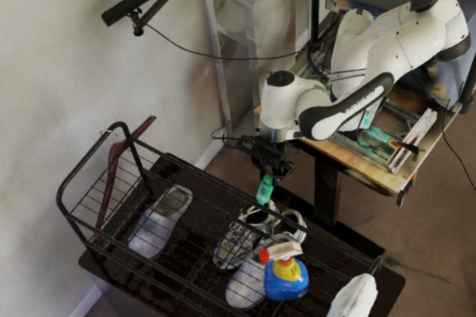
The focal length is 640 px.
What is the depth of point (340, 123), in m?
1.59
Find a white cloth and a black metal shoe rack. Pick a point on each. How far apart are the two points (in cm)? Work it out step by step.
White cloth: at (363, 286), depth ≈ 149.2 cm
Black metal shoe rack: at (373, 270), depth ≈ 151.3 cm
Difference in the image plane ≈ 4.6 cm
Depth difference = 151.3 - 149.2 = 2.1 cm
Total distance = √(difference in the image plane² + depth difference²) = √(4.6² + 2.1²) = 5.1 cm
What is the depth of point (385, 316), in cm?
189.9
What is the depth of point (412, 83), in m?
2.25
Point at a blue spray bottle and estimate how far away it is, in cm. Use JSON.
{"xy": [296, 272], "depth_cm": 144.9}
